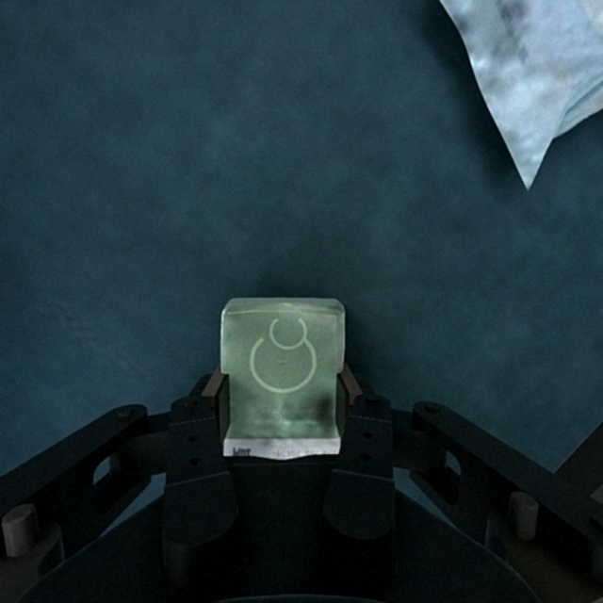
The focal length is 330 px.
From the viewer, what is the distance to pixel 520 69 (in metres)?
0.12

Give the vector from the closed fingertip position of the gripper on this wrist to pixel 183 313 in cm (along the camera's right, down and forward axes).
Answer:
(-5.1, -3.3, 1.3)

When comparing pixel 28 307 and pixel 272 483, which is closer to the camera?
pixel 272 483

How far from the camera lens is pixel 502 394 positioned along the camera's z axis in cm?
17.7

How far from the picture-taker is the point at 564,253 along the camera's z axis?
0.17 metres

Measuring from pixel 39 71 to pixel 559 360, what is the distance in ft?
0.94

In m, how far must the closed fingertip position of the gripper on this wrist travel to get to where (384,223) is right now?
0.09

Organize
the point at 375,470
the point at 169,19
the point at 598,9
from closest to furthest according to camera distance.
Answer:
1. the point at 375,470
2. the point at 598,9
3. the point at 169,19

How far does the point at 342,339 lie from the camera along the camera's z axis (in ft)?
0.45

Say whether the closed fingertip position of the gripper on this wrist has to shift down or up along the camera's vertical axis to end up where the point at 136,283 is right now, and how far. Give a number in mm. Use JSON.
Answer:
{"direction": "up", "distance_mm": 48}

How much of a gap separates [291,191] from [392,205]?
0.161 ft

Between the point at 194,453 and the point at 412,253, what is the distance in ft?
0.43

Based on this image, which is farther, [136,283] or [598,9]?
[136,283]

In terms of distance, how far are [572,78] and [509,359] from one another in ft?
0.41

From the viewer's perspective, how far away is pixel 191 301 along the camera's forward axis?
163 millimetres

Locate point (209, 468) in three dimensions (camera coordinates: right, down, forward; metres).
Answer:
(-0.019, 0.035, 0.069)

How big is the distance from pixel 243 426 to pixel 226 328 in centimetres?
4.4

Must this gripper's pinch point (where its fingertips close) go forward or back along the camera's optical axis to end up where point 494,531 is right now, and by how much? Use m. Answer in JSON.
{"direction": "back", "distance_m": 0.082}

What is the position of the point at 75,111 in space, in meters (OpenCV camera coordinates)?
(-0.101, -0.085, 0.147)

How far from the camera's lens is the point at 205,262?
0.16 metres

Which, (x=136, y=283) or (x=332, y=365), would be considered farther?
(x=136, y=283)

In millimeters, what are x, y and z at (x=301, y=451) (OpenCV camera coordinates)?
(0, 66, 143)

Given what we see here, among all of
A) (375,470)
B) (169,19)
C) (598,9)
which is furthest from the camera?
(169,19)

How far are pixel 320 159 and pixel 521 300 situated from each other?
0.12m

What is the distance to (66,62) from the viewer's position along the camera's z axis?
14.3 cm

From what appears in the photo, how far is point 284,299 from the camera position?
0.483ft

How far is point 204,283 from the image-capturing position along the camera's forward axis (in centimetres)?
16.2
